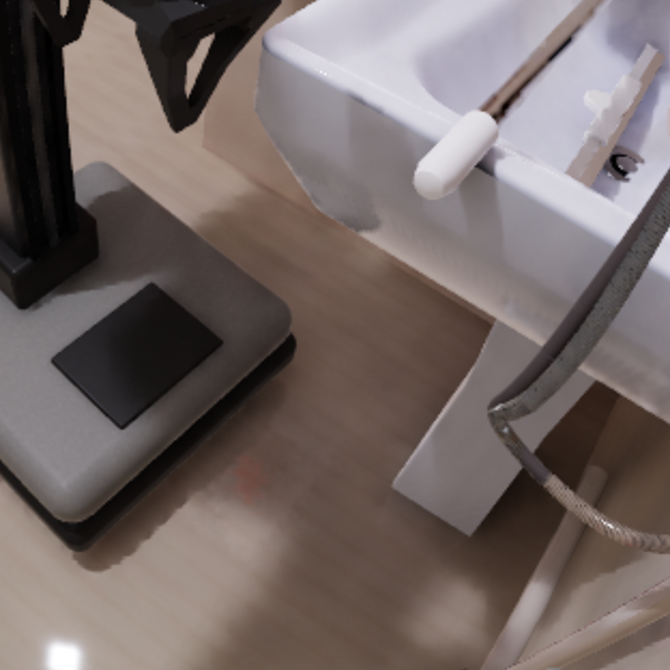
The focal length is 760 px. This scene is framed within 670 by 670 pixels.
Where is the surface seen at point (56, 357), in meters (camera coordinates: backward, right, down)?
(-1.008, -0.382, 0.037)

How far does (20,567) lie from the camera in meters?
1.02

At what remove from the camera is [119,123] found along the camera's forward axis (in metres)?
1.58

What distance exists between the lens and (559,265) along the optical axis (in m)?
0.46

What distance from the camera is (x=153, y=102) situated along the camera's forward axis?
1638 millimetres

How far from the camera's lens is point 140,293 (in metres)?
1.09

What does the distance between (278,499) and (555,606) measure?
1.502 ft

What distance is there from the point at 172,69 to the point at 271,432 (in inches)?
38.86

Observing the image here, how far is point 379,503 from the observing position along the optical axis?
46.84 inches

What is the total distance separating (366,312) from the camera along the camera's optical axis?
4.600 ft

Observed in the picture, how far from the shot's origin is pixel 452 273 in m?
0.55

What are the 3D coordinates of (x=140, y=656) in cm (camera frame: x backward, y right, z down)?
(-99.0, -27.2, 45.5)

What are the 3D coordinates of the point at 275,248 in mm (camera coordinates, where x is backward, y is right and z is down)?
(-1454, -113, -166)

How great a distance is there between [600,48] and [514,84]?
443mm

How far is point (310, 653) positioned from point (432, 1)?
868 millimetres

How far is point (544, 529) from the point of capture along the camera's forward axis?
1.21 m

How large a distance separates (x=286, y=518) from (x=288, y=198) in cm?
67.4
